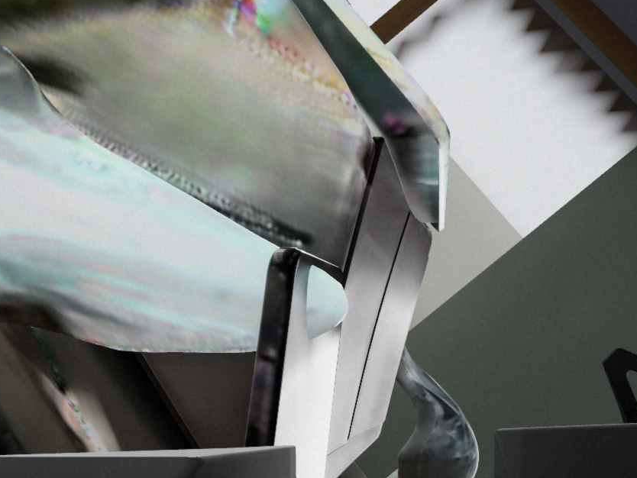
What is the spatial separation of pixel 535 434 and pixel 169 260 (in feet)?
0.482

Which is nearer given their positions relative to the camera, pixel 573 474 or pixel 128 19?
pixel 573 474

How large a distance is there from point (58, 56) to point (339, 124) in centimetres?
12.3

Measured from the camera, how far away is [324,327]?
0.208 meters

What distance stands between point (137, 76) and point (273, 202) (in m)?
0.077

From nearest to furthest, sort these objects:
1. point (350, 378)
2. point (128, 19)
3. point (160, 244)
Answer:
1. point (160, 244)
2. point (128, 19)
3. point (350, 378)

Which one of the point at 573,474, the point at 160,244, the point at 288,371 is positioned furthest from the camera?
the point at 160,244

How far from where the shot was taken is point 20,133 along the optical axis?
0.752 feet

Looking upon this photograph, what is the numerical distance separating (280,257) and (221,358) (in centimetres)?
8.1

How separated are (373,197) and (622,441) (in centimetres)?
19.6

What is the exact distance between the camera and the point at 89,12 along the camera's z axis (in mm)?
268

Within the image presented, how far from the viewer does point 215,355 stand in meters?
0.256

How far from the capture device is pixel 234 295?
0.693 feet

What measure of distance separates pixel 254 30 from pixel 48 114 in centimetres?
8.3

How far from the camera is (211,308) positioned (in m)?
0.215

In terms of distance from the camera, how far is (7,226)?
0.225 meters

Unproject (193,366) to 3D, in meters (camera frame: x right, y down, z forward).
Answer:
(-0.050, 0.051, 0.258)

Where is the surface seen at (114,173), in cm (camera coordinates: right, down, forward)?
(-7.0, -2.2, 22.4)

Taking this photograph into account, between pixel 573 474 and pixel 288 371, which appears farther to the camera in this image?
pixel 288 371

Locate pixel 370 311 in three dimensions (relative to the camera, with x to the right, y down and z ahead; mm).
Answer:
(27, 37, 332)

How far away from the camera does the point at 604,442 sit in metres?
0.074

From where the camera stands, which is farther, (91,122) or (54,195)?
(91,122)

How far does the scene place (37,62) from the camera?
0.894 feet
